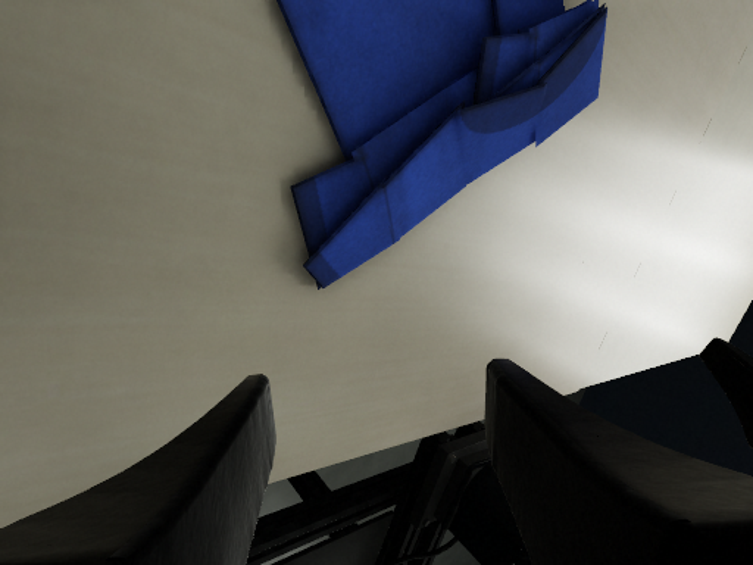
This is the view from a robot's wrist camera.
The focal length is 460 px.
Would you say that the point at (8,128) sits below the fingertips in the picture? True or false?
false

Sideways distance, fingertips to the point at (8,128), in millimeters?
147 mm left

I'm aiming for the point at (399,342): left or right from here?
right

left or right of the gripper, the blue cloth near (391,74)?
right

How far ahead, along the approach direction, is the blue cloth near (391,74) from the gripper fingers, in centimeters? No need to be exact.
approx. 21 cm

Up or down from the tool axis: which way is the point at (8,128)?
up

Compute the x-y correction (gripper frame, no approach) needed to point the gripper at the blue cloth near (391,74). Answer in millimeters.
19 mm right; 98 mm up

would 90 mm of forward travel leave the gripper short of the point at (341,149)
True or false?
true

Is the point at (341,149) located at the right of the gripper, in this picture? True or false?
false

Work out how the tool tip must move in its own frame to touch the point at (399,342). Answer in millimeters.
33 mm right; 120 mm down; 274 mm forward

